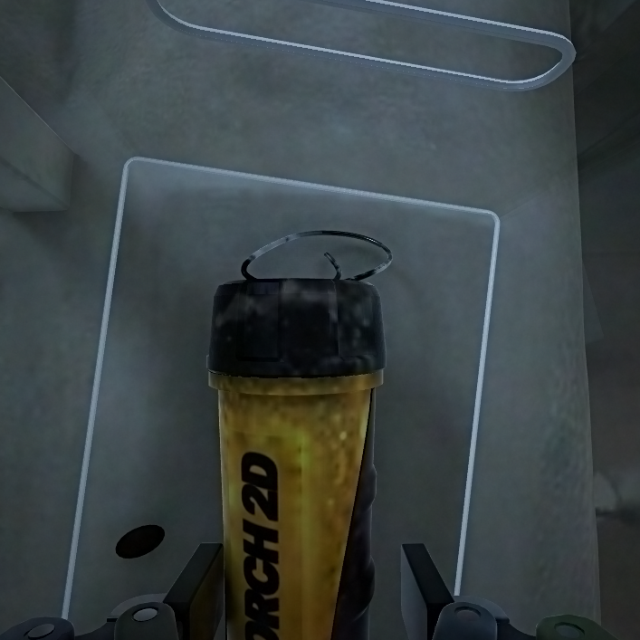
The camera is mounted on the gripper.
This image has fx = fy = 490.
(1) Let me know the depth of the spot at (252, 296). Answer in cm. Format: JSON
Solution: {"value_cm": 12.3}
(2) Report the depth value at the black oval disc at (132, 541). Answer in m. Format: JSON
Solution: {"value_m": 0.170}
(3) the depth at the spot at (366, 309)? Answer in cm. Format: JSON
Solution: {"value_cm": 12.9}
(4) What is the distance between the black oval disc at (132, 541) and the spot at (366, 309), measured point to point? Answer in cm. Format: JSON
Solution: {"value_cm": 11.9}
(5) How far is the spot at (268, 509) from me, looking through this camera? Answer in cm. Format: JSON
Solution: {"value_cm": 12.2}
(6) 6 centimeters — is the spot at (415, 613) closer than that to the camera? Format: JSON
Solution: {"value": false}
